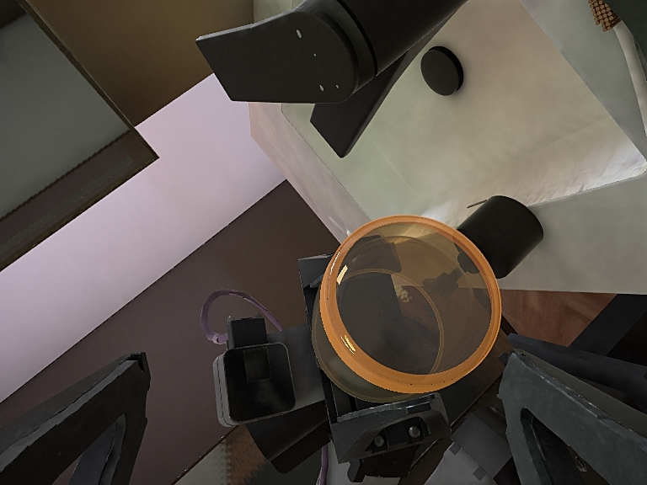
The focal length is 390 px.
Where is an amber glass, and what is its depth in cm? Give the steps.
Pixel: (422, 293)
Edge pixels: (313, 308), (501, 308)
Size in the image = 501 − 313 = 188 px
Real size ≈ 6.8 cm
Distance = focal length × real size / size in the image = 390 × 6.8 / 188 = 14.1 cm
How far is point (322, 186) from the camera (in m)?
0.895
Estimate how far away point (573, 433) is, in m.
0.071
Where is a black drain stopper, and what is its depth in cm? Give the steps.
Pixel: (436, 78)
Edge pixels: (422, 56), (456, 89)
Size in the image = √((456 − 422)² + (89 − 56)²) = 47 px
Real size ≈ 6.6 cm
Distance = focal length × real size / size in the image = 390 × 6.6 / 47 = 54.8 cm
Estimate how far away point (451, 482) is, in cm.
43.0
